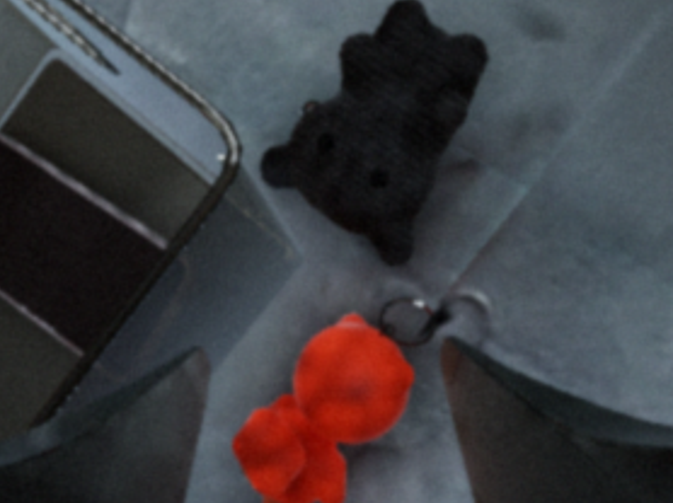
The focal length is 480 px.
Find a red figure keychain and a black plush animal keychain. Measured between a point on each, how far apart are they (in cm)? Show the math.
Red figure keychain: pixel (337, 373), depth: about 17.7 cm
Black plush animal keychain: pixel (424, 73), depth: about 16.2 cm
Offset in the image plane: about 10.9 cm
Depth offset = 17.7 - 16.2 = 1.5 cm
Distance = sqrt(offset in the image plane^2 + depth offset^2) = sqrt(10.9^2 + 1.5^2) = 11.0 cm
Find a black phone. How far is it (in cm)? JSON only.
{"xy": [3, 243], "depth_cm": 23.8}
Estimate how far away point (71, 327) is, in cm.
22.8
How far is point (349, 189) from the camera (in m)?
0.17
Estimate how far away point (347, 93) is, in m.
0.17
